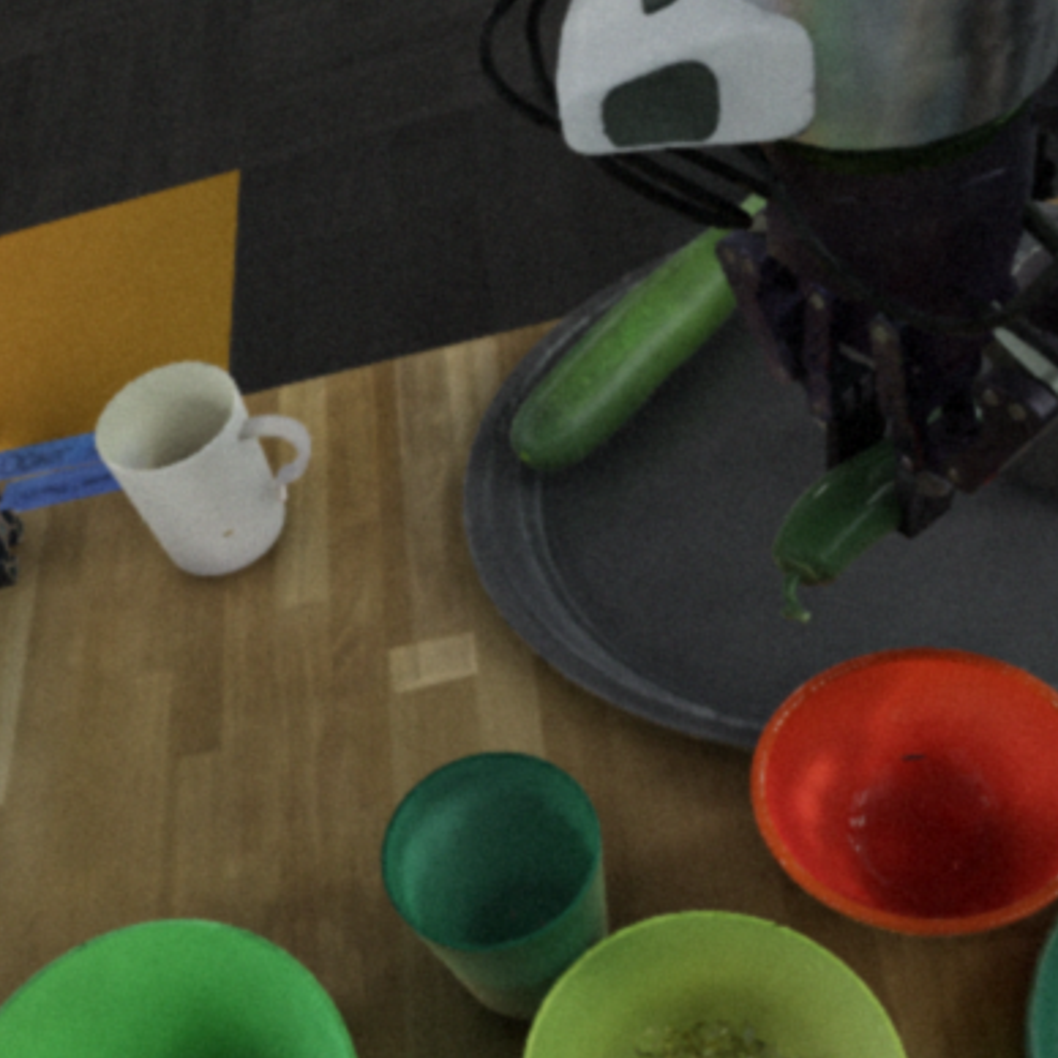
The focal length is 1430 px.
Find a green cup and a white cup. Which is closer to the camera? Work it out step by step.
Green cup: pixel (467, 833), depth ≈ 53.2 cm
White cup: pixel (178, 514), depth ≈ 67.6 cm
Depths: 53.2 < 67.6
Closer: green cup
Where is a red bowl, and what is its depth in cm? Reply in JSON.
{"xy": [871, 846], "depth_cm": 52.7}
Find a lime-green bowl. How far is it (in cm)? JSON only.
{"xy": [835, 1010], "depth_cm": 47.0}
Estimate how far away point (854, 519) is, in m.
0.499
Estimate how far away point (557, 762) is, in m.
0.592
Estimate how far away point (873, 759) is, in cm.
53.4
